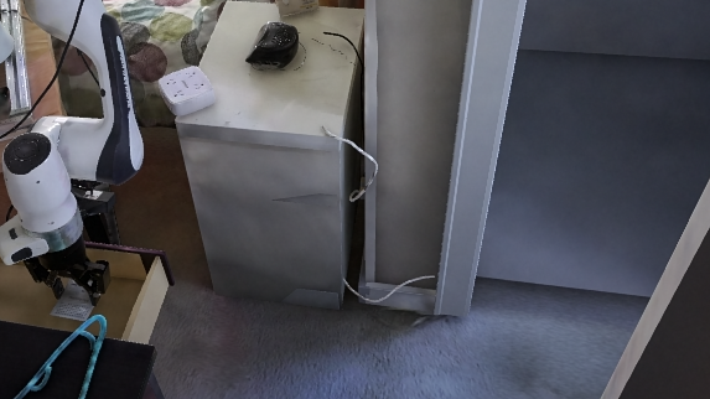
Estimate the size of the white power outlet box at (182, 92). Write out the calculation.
True size: about 10.7 cm
Edges: (163, 100), (209, 82)
Apparent size = sqrt((209 - 163)^2 + (100 - 82)^2) = 49 px
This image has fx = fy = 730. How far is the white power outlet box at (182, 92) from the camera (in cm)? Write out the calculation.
Depth = focal length * true size / apparent size = 730 * 10.7 / 49 = 159.4 cm
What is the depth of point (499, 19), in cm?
126.2
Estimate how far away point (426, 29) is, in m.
1.331
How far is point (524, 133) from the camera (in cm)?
237.1
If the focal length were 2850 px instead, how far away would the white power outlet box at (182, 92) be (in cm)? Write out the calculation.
Depth = focal length * true size / apparent size = 2850 * 10.7 / 49 = 622.3 cm
